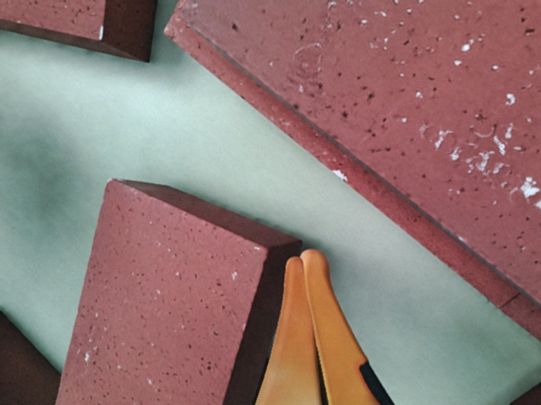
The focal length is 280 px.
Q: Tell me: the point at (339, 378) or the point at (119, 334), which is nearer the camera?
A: the point at (339, 378)
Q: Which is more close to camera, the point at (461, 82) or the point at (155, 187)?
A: the point at (461, 82)
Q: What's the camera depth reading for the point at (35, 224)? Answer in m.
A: 0.246 m
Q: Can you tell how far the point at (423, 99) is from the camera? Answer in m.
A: 0.094 m
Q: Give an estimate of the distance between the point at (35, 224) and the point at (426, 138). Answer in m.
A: 0.303 m
